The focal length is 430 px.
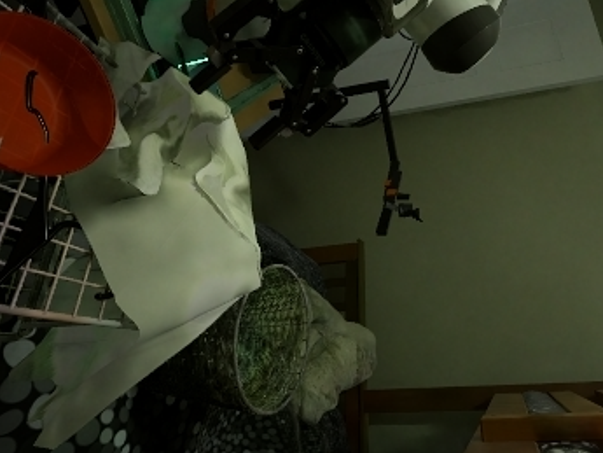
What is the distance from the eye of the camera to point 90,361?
0.61m

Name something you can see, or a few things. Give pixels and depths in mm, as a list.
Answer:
- orange-red bowl (81, 98): 409 mm

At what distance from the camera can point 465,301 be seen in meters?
1.75

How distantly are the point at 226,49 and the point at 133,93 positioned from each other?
18.7 centimetres

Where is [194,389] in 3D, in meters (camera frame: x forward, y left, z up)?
(0.885, 0.169, -0.278)

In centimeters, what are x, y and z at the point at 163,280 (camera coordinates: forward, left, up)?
(48.2, 12.6, -4.7)

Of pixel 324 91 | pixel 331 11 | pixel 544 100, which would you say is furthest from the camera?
pixel 544 100

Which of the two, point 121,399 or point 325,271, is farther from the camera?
point 325,271

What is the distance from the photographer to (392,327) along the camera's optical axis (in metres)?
1.86

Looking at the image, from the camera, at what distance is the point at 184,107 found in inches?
19.42

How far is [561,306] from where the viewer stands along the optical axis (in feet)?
5.16

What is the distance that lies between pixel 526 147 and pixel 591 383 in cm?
98.8

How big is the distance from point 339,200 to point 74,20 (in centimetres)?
131.3

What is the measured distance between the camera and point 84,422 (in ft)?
1.76

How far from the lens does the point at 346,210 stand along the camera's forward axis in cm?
210.4

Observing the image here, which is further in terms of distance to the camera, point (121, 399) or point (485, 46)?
point (121, 399)

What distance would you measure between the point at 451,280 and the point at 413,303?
0.19 m

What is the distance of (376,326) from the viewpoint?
1.89 meters
